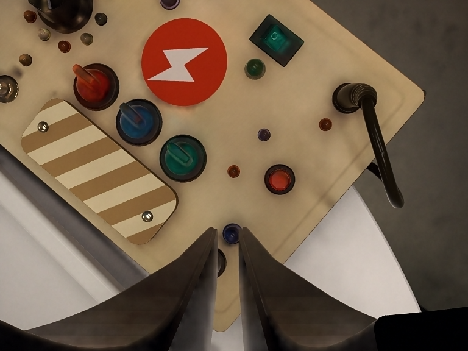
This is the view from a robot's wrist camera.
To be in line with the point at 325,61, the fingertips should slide 44 mm to the right.
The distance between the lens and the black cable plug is 146 mm.
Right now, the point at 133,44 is 113 mm from the gripper tips.
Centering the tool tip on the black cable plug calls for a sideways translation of 50 mm to the right.
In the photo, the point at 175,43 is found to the left of the gripper.
